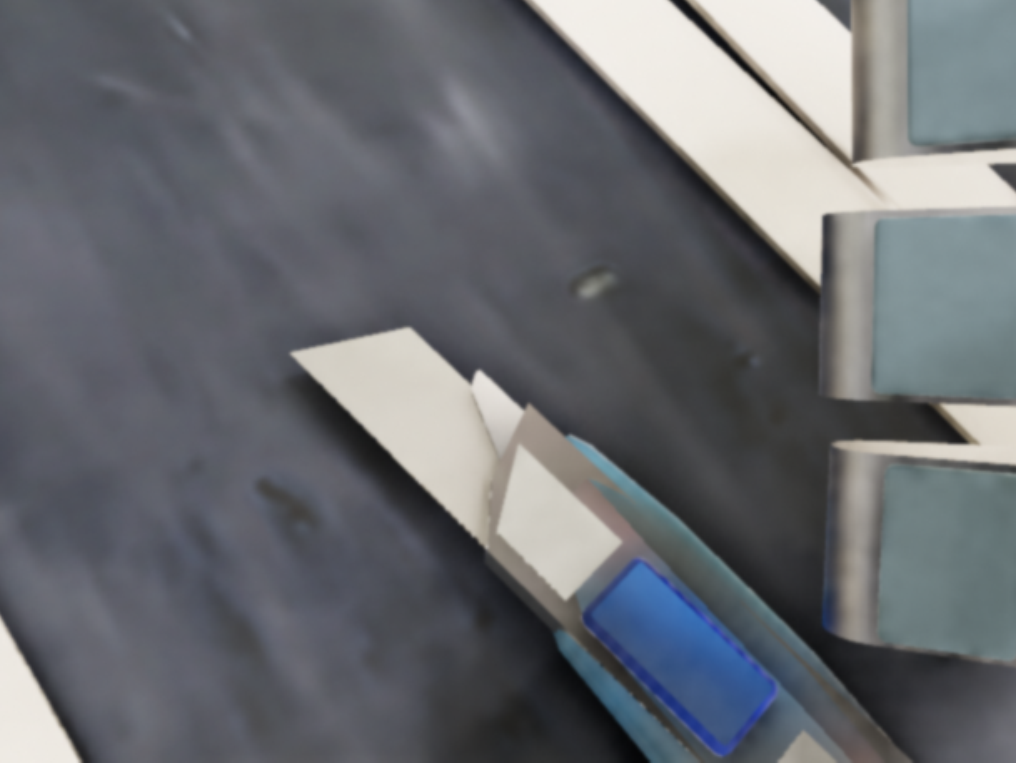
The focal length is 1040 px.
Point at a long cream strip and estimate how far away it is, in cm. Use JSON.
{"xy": [639, 55], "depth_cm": 22.3}
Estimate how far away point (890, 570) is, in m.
0.13
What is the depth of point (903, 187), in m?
0.21
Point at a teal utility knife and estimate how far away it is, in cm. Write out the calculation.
Pixel: (623, 590)
Opposite edges: (537, 614), (661, 504)
Apparent size = sqrt((661 - 537)**2 + (614 - 504)**2) = 166 px
Physical size ~ 2.7 cm
Depth = focal length * physical size / apparent size = 1040 * 2.7 / 166 = 16.9 cm
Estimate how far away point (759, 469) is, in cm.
18.7
